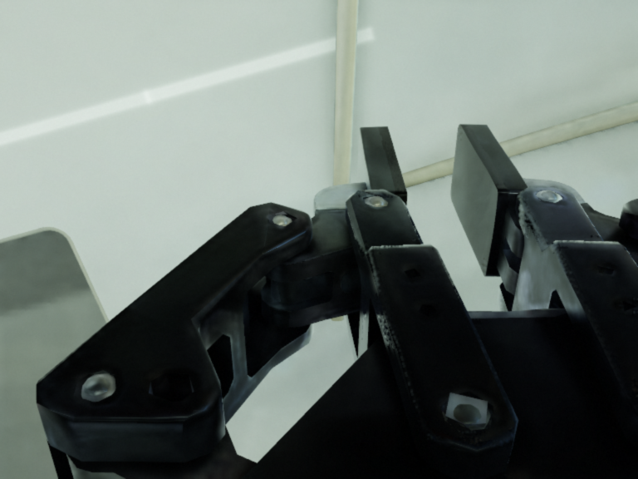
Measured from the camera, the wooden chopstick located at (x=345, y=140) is 22.8 cm away.
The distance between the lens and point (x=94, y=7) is 20.8 cm.
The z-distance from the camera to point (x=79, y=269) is 42.3 cm.
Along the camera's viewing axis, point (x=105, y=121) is 22.2 cm out.
